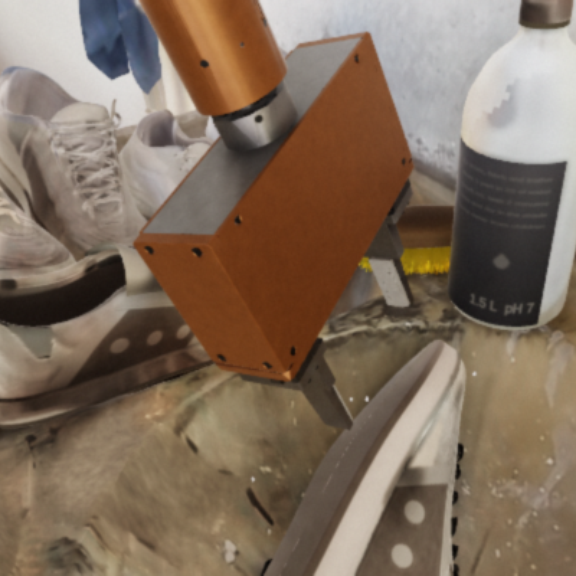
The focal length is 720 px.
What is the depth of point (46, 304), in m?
0.577
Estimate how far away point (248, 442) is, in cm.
56.2
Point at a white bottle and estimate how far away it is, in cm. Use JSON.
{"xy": [545, 134], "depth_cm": 46.8}
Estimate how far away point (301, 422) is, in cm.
58.1
